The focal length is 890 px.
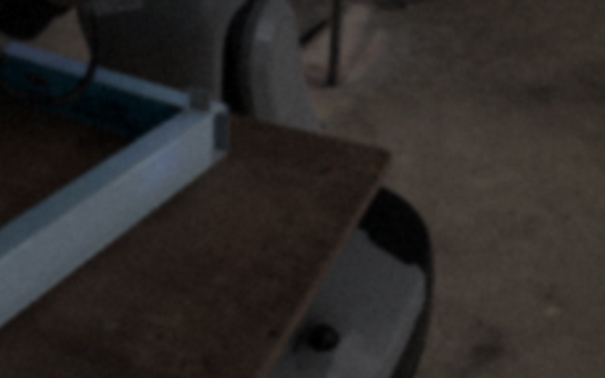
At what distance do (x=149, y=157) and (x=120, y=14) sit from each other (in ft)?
1.04

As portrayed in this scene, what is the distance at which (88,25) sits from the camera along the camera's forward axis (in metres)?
1.02

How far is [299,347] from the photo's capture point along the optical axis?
1.28 m

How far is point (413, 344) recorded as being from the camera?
4.725 ft

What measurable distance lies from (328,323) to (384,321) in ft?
0.36

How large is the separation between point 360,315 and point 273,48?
0.48 m

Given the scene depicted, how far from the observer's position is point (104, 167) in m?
0.70

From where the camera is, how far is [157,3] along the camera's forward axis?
96.6cm

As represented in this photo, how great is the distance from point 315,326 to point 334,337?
3.2 centimetres

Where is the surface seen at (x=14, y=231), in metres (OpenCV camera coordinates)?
(-0.198, 0.029, 0.629)

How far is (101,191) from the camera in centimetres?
68.0

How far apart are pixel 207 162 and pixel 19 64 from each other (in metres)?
0.22

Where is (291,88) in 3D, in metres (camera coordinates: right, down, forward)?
(-0.013, -0.130, 1.165)

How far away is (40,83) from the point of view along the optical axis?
87.8 cm

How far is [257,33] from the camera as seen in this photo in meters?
1.04

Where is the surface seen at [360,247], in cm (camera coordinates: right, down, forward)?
(9.8, 9.8, 150.2)

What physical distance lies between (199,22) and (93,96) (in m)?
0.17

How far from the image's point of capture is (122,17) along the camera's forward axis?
98.5 cm
